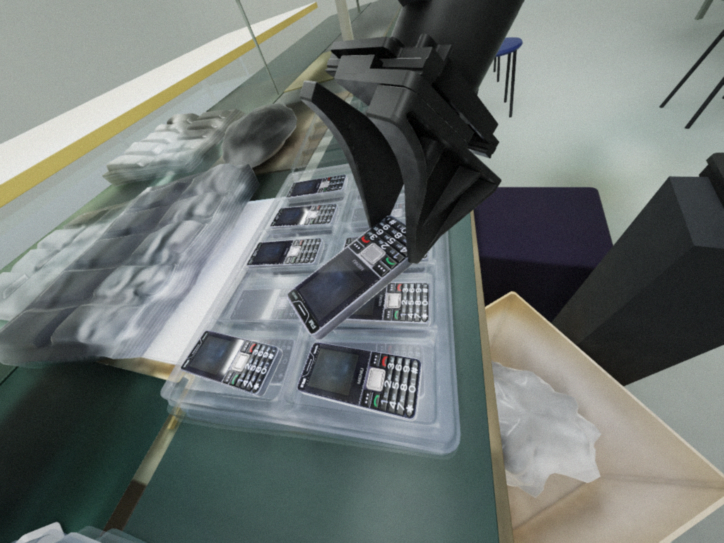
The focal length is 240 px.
[INFO] the grey lumpy container at (167, 246) camera range (millimeters): 420
[INFO] the spot at (65, 237) observed depth (millimeters): 701
[INFO] depth at the spot at (216, 343) (millimeters): 296
